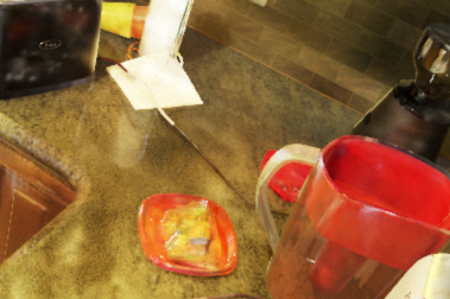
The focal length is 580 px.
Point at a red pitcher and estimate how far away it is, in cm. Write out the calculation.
Location: (353, 184)
Edge pixels: (267, 290), (413, 153)
Size in pixels = sqrt((413 - 267)^2 + (290 - 153)^2) = 200 px
Physical size ≈ 28.2 cm
Distance = focal length * physical size / size in pixels = 580 * 28.2 / 200 = 81.8 cm
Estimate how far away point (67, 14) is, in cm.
100.4
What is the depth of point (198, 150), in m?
1.065
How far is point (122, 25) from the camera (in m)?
1.289
